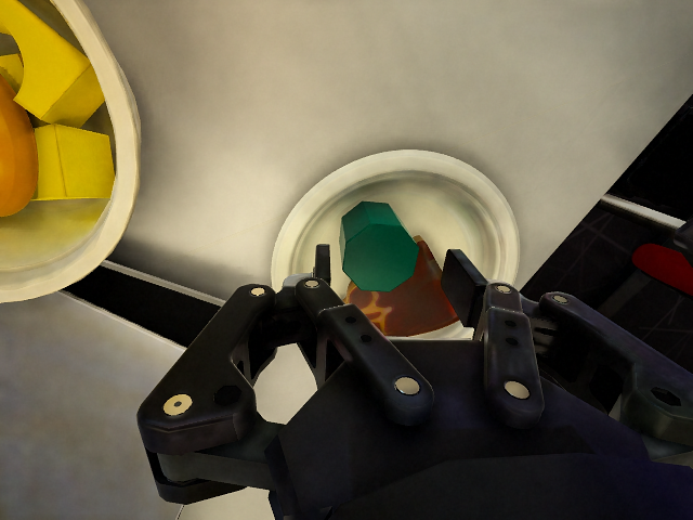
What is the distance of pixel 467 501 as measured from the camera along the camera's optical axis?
0.039 metres

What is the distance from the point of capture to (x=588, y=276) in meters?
1.137

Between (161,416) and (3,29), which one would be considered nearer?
(161,416)

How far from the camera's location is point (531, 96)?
0.183 metres

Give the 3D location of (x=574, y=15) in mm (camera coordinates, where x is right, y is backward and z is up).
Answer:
(114, -169, 122)

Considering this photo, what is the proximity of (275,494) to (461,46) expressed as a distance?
0.201 metres

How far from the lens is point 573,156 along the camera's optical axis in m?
0.199

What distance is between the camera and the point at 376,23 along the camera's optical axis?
0.539 feet

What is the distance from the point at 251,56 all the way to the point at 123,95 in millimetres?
72

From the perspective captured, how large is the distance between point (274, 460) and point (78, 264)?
13.0 cm

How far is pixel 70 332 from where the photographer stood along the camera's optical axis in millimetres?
173

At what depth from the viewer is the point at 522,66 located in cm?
17.7

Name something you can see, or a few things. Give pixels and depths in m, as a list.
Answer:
- dark green block [380,251]: 0.169 m
- yellow block [93,173]: 0.155 m

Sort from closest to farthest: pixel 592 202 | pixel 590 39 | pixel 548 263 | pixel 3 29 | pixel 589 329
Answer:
pixel 589 329
pixel 3 29
pixel 590 39
pixel 592 202
pixel 548 263

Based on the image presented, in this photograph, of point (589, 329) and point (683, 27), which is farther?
point (683, 27)

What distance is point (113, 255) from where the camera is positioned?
206 mm

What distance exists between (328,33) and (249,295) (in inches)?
5.31

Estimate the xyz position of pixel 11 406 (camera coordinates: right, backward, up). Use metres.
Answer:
(-0.196, -0.198, -0.086)
